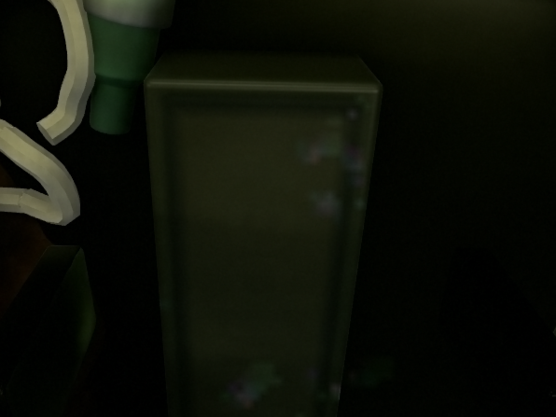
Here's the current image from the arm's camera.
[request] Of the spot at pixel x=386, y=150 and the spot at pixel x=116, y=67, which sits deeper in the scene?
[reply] the spot at pixel x=386, y=150
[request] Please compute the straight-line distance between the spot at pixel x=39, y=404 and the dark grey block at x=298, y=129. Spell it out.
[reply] seventy-one millimetres
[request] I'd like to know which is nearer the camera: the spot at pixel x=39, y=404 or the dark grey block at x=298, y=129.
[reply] the spot at pixel x=39, y=404
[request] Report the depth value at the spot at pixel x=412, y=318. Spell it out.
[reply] one hundred seventy-nine millimetres
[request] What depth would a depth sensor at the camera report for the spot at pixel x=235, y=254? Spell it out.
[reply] one hundred twenty-six millimetres
